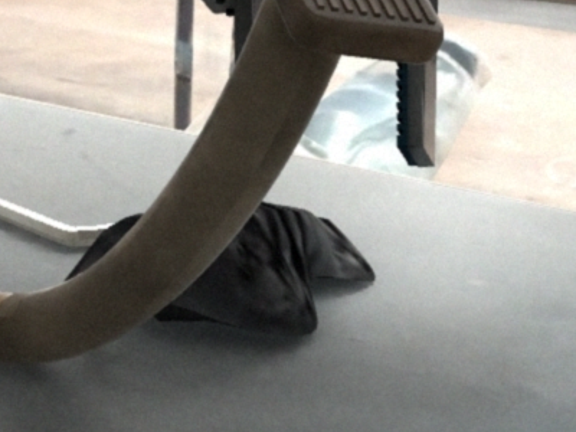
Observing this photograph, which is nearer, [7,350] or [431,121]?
[7,350]

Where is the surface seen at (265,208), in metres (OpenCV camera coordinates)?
(-0.007, -0.003, 0.429)

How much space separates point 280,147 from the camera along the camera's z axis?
0.283 metres

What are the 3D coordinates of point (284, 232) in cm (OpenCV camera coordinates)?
(-0.1, 0.5, 42.5)

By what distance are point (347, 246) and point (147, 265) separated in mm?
170

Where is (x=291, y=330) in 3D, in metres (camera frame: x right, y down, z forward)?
(0.001, 0.035, 0.391)

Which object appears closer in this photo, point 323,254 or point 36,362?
point 36,362

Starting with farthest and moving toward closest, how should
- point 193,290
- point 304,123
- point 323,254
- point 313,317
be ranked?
point 323,254
point 313,317
point 193,290
point 304,123

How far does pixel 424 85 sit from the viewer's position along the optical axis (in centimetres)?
44.5

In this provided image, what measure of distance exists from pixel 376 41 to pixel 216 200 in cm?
5.6

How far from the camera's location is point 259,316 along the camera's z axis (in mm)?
384

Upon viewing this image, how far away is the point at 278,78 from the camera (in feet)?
0.898

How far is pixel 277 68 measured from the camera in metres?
0.273

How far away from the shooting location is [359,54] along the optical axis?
26.0 cm

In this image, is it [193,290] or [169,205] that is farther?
[193,290]

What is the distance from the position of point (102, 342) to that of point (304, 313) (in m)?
0.086

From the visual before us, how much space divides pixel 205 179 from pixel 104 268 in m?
0.047

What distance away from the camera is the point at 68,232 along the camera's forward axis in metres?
0.469

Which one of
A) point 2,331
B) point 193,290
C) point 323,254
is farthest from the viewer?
point 323,254

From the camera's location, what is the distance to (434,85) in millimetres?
463

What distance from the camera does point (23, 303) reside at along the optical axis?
1.150 ft

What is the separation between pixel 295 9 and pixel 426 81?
199 mm

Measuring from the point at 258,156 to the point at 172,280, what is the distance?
4.4 cm
